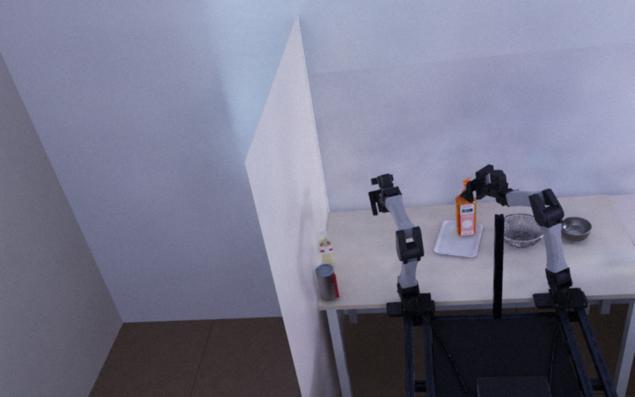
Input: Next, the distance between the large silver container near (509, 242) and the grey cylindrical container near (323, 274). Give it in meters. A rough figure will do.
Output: About 0.9 metres.
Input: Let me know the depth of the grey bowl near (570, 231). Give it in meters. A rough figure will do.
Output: About 2.8 metres.
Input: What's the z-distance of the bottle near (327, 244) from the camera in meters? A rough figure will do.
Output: About 2.8 metres.
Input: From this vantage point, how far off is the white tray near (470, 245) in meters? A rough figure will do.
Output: About 2.8 metres.
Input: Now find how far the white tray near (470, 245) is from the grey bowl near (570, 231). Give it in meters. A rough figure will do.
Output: About 0.4 metres.
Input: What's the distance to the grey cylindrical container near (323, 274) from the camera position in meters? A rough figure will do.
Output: About 2.6 metres.
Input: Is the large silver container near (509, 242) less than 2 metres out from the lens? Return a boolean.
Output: False
